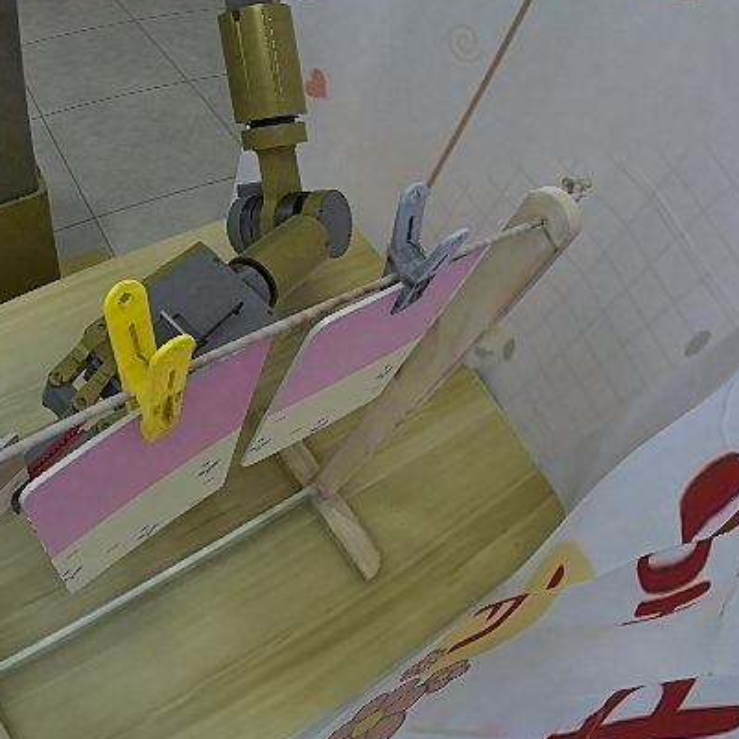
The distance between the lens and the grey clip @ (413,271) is 8.0 inches.
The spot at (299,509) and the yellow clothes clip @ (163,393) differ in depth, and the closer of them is the yellow clothes clip @ (163,393).
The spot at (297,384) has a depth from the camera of 9.0 inches.
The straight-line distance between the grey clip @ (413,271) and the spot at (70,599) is 19.3 inches.
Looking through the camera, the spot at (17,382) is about 22.7 inches away.
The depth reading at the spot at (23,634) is 17.8 inches.
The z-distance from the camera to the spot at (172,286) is 14.2 inches.
